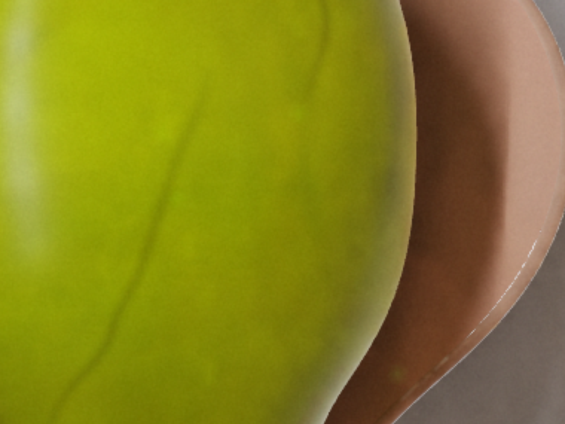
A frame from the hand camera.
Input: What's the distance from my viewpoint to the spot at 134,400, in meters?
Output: I'd say 0.094 m.
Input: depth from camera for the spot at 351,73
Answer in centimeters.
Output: It's about 9.6 cm away.
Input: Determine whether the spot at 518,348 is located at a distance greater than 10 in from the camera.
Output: nope
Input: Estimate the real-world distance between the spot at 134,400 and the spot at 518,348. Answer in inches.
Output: Close to 4.4 in.
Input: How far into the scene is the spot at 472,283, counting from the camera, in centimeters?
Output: Approximately 12.8 cm.
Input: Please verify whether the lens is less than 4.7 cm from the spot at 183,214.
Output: nope
